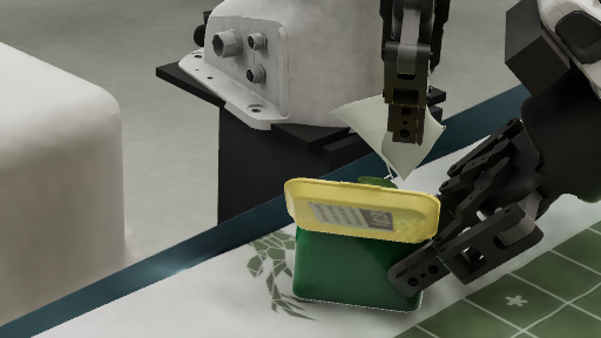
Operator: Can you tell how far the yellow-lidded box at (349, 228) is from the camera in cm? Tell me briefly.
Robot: 71.0 cm.
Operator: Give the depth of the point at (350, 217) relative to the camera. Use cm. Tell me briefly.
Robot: 69.7 cm from the camera.
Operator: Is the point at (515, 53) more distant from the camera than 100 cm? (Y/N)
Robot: N.
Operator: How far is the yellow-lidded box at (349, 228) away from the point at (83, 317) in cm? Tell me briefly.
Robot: Just about 17.5 cm.
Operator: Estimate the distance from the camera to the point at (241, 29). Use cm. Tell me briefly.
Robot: Around 103.5 cm.
